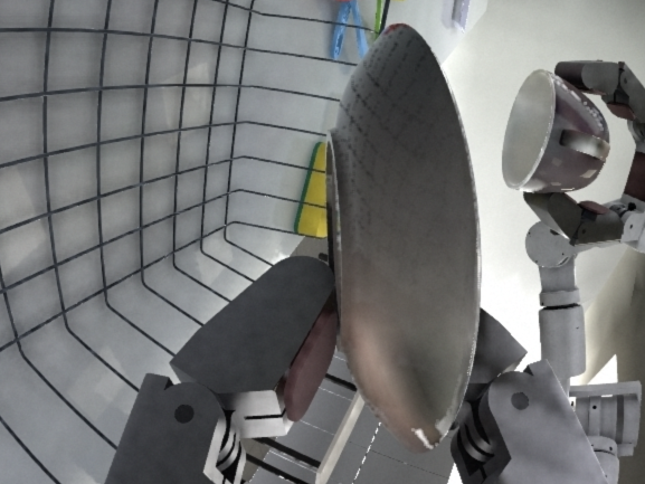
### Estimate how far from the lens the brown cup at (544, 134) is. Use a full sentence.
Seen from the camera, the brown cup at (544, 134) lies at a depth of 12.9in.

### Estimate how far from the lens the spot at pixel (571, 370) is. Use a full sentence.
Seen from the camera, the spot at pixel (571, 370) lies at a depth of 23.7in.

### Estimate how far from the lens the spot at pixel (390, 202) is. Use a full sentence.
Seen from the camera, the spot at pixel (390, 202) lies at a depth of 3.5in.

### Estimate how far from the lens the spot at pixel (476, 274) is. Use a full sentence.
Seen from the camera, the spot at pixel (476, 274) lies at a depth of 2.9in.

